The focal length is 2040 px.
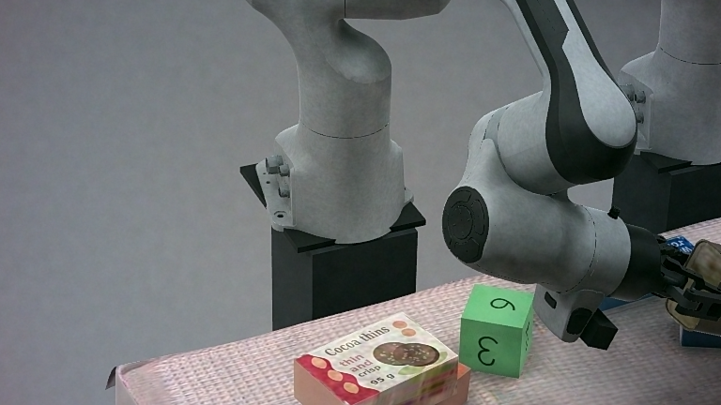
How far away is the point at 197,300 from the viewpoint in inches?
142.63

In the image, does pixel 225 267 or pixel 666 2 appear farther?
pixel 225 267

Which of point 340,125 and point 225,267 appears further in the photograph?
point 225,267

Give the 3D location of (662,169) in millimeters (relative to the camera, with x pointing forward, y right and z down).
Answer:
(2629, 390, -43)

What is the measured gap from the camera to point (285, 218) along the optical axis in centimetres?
250.5

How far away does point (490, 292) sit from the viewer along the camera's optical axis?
2273mm

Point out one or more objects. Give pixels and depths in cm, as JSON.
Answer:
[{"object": "green numbered cube", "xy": [502, 352], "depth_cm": 224.1}]

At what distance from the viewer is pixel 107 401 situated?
337.2cm

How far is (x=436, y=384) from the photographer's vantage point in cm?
212.5

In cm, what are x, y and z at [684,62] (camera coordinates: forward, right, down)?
(259.1, 41.3, -17.9)

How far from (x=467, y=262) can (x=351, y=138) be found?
536 millimetres

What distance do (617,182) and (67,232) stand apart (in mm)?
1368

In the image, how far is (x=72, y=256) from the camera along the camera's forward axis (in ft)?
12.257

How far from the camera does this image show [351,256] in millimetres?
2485

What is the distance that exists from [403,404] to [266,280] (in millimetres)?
1589

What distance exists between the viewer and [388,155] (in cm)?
247.1

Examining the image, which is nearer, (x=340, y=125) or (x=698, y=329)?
(x=698, y=329)

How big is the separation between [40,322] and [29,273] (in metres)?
0.156
